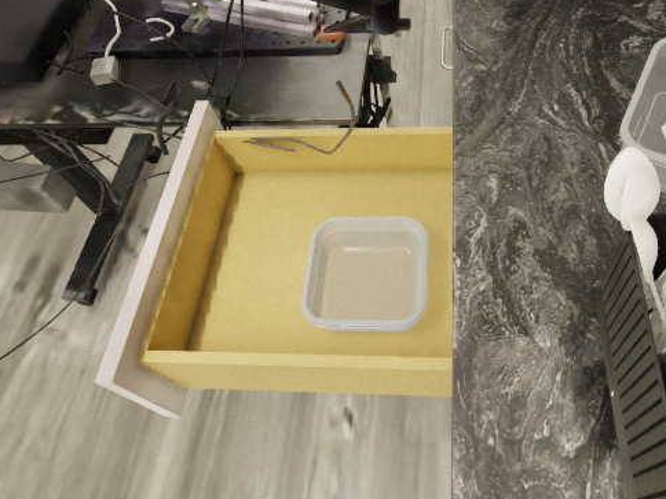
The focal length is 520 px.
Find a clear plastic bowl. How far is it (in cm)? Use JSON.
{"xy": [391, 274], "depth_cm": 69.2}
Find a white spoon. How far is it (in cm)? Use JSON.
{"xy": [650, 250], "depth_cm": 32.5}
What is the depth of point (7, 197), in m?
1.107
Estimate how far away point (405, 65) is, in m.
1.964
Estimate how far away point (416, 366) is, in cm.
54.5
